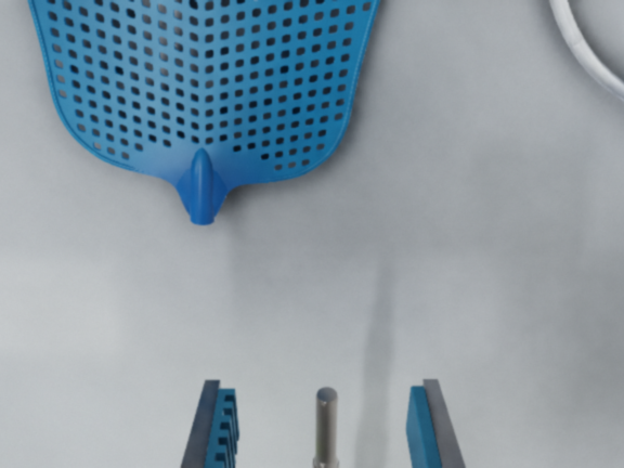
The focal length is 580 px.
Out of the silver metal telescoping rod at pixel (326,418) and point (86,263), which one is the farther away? Point (86,263).
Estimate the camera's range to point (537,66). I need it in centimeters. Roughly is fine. Approx. 17 cm.
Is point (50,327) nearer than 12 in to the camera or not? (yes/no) Yes.
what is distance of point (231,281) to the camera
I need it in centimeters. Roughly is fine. Approx. 21 cm.
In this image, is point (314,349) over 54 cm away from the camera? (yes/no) No.
